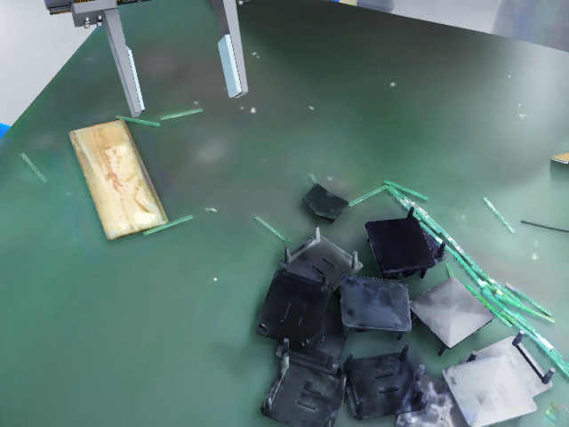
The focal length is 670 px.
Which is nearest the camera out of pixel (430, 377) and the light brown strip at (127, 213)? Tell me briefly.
Looks like pixel (430, 377).
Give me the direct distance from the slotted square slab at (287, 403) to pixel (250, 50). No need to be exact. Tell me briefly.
Around 36 centimetres.
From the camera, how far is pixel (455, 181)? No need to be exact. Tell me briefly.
It's 53 centimetres away.
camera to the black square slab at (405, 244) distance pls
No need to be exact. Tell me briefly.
46 centimetres or so.
